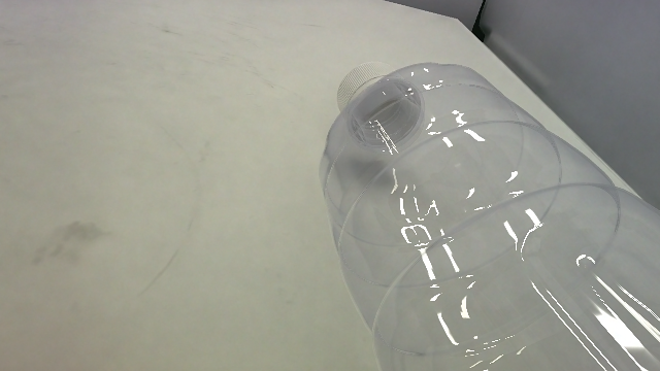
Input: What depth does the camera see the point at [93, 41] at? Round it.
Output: 24 cm
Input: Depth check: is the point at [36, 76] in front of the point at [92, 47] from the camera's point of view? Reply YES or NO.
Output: YES
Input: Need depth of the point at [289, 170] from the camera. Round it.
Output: 18 cm
